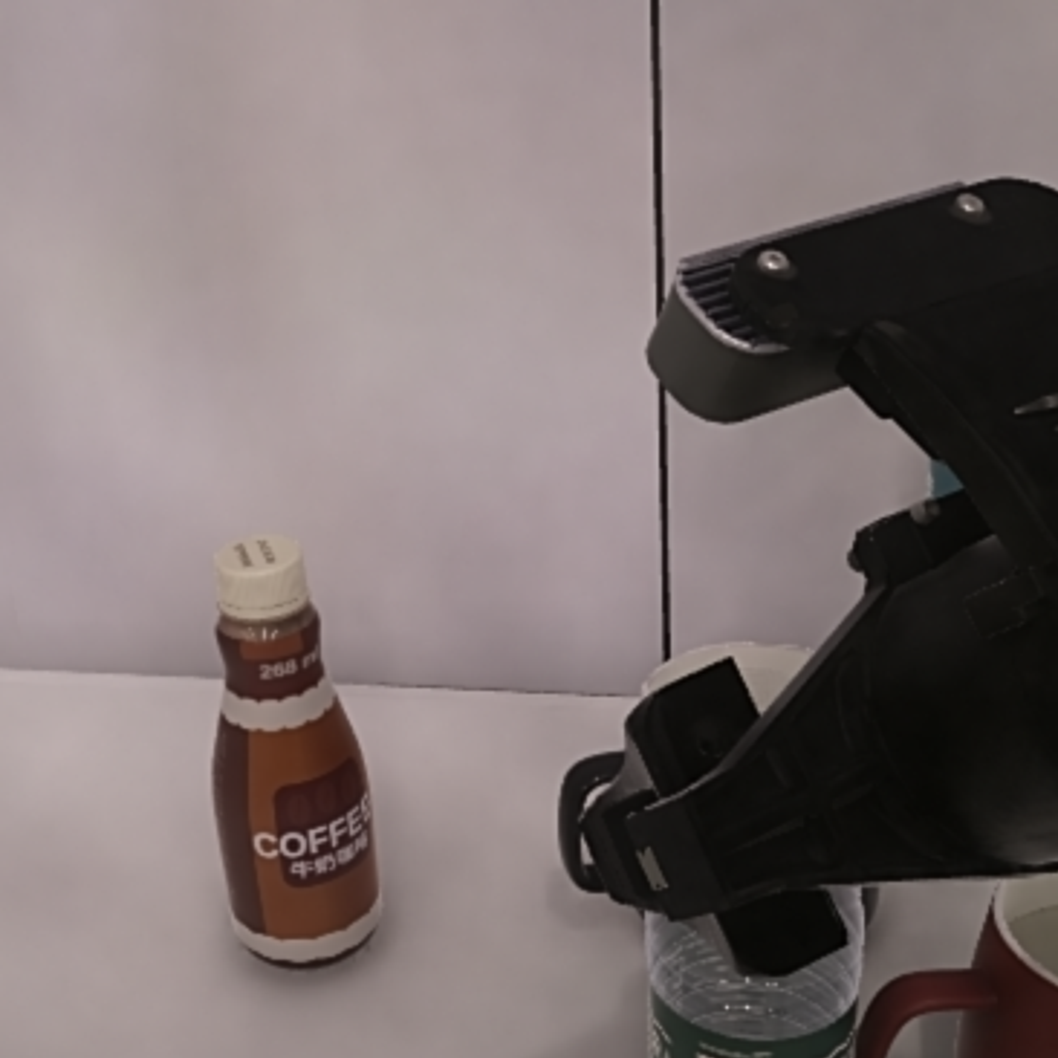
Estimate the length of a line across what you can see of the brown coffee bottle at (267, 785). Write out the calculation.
True size ≈ 5.7 cm
Endpoints: (211, 792), (366, 773)
Size in pixels = sqrt((366 - 211)^2 + (792 - 773)^2) = 156 px
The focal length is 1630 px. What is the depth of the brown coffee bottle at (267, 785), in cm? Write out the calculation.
Depth = focal length * true size / size in pixels = 1630 * 5.7 / 156 = 59.6 cm
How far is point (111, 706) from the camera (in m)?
0.811
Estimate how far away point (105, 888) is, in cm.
67.9
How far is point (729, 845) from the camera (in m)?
0.268
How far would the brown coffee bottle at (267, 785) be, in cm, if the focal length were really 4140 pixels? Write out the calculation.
Depth = focal length * true size / size in pixels = 4140 * 5.7 / 156 = 151.3 cm
